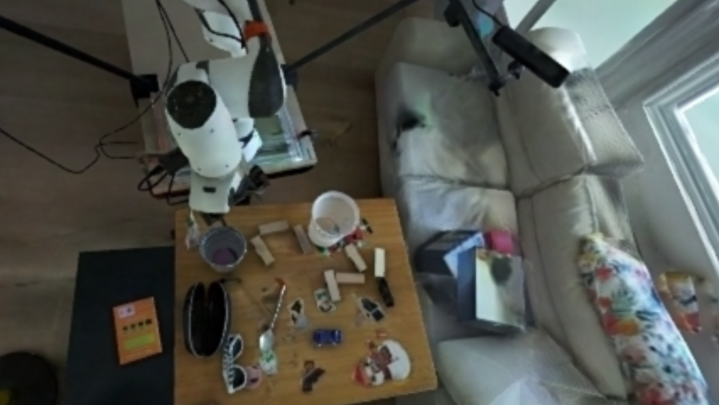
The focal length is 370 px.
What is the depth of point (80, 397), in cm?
119.7
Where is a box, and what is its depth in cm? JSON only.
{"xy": [495, 289], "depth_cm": 153.5}
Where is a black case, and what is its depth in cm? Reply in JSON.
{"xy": [210, 336], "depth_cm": 84.7}
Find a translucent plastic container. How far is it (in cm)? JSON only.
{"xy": [324, 213], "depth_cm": 100.3}
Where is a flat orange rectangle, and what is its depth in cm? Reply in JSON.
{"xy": [135, 346], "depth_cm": 127.5}
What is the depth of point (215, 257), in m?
0.878
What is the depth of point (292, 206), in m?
1.020
